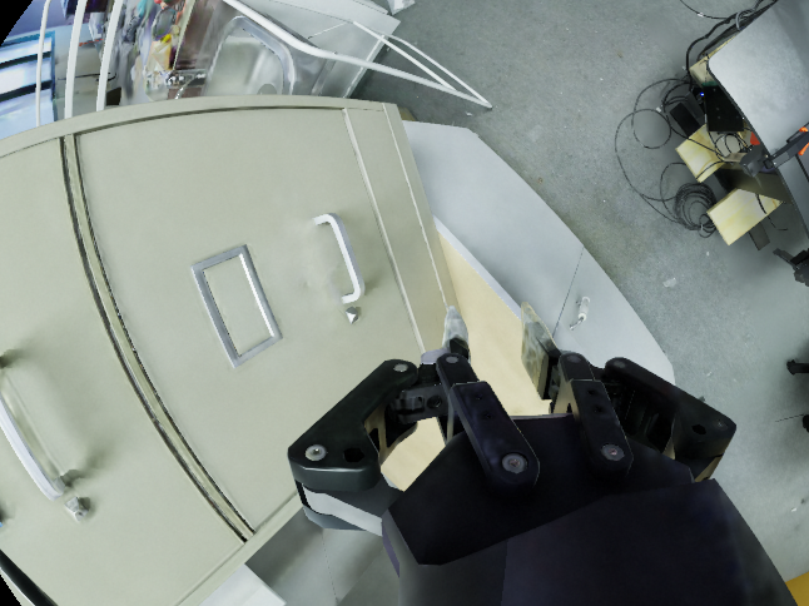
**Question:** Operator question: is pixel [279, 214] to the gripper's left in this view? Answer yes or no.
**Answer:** Yes.

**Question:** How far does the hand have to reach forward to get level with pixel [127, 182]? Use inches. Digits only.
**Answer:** 0.7

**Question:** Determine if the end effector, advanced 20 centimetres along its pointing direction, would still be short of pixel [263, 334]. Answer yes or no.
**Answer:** No.

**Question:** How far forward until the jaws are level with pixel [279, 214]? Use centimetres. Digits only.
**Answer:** 13.0

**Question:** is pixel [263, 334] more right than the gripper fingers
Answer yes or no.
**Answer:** No.

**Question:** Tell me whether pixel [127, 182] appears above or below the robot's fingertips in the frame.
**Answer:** Above.

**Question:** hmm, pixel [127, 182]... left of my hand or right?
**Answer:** left

